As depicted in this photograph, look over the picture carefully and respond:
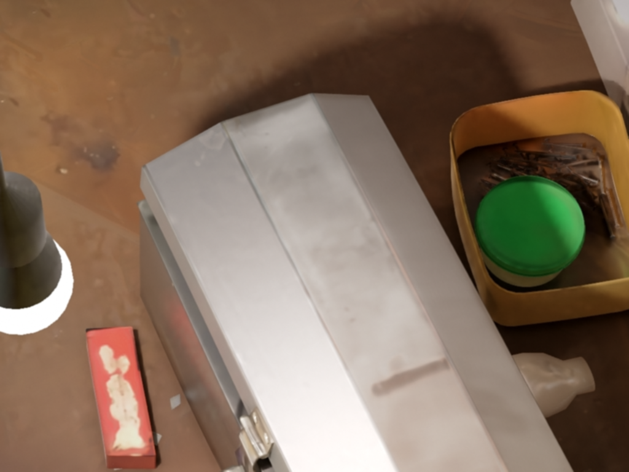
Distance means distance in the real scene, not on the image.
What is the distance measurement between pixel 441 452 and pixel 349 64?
0.560m

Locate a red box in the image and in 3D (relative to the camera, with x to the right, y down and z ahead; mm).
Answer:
(121, 448), at (-161, 177, 1796)

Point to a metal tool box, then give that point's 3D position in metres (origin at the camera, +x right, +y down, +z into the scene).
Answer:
[247,218], at (-0.050, -0.013, 1.628)

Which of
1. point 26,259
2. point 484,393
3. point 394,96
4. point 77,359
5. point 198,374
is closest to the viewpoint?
point 26,259

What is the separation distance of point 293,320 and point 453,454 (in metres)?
0.155

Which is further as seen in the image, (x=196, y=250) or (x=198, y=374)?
(x=198, y=374)

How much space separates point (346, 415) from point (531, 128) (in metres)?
0.487

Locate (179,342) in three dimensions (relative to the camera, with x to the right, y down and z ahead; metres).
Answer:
(-0.111, 0.088, 1.778)

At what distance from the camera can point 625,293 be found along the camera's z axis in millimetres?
1871

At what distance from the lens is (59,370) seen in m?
1.865

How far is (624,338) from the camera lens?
190.2cm

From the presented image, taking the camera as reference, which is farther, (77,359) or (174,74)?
(174,74)

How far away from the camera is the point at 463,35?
203.6 cm

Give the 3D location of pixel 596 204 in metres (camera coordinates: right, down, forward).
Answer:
(0.255, -0.028, 1.943)

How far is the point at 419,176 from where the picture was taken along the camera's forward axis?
77.41 inches

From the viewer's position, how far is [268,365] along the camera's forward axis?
1592 mm

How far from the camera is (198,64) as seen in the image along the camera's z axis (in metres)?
2.009

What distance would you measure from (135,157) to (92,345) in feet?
0.695

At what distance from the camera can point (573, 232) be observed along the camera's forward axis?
1872mm
